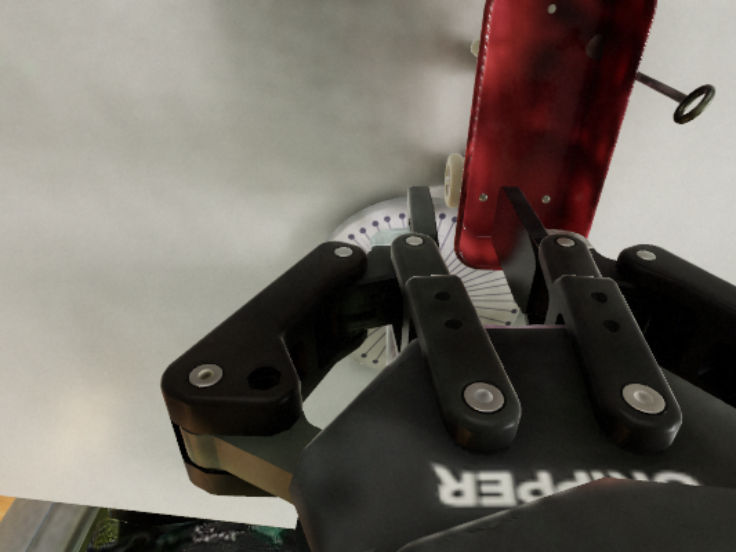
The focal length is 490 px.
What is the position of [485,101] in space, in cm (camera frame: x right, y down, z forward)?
(4.0, -6.0, 16.9)

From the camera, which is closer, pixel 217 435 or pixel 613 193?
pixel 217 435

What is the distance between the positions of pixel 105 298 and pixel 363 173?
149mm

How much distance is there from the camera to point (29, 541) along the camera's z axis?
795mm

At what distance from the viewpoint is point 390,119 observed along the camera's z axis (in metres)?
0.20

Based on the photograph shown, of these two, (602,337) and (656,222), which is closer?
(602,337)

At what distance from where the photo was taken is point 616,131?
0.15 metres

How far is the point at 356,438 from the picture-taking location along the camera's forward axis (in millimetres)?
78

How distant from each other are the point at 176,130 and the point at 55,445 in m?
0.24

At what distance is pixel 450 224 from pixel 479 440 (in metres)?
0.15

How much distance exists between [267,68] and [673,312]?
160 mm

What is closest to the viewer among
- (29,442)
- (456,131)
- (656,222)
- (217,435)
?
(217,435)

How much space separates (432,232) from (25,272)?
0.710 feet

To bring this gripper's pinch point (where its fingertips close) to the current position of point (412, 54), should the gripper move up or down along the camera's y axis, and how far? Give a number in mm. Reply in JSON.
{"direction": "up", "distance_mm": 61}

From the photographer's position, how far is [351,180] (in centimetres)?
21.4

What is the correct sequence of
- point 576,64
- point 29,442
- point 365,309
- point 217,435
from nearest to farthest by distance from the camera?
point 217,435
point 365,309
point 576,64
point 29,442

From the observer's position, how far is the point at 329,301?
0.12 metres

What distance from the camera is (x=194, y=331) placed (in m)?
0.27

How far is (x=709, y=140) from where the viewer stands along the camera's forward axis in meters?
0.20

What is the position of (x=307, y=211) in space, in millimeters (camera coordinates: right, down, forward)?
(-27, -29, 224)

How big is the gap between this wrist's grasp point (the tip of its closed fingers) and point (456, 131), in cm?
4.8

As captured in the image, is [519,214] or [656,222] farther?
[656,222]

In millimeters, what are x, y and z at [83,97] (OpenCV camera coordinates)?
(-112, -71, 198)

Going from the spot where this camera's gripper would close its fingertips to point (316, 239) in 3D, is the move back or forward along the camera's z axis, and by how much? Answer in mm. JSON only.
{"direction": "forward", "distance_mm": 61}

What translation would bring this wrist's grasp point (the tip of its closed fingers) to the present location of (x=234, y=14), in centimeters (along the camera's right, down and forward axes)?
(-8.0, -7.2, 0.9)

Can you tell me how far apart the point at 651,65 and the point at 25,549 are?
101.4cm

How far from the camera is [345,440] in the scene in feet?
0.26
